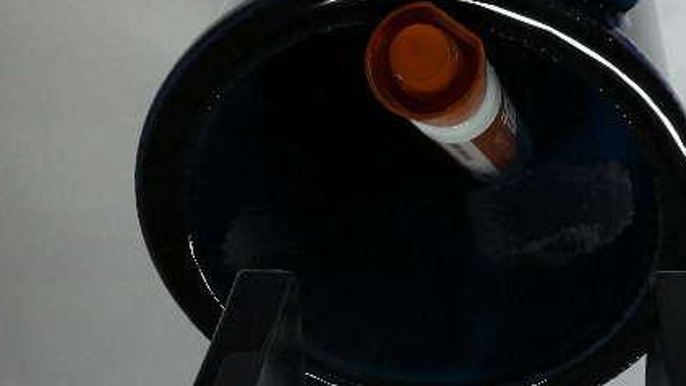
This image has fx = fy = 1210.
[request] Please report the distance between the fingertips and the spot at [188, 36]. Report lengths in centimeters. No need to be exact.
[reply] About 17 cm
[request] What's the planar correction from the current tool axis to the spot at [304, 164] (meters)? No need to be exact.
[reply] Left by 0.04 m, down by 0.04 m
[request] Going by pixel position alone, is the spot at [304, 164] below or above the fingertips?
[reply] Above
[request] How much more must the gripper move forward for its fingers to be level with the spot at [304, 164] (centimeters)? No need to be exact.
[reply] About 11 cm
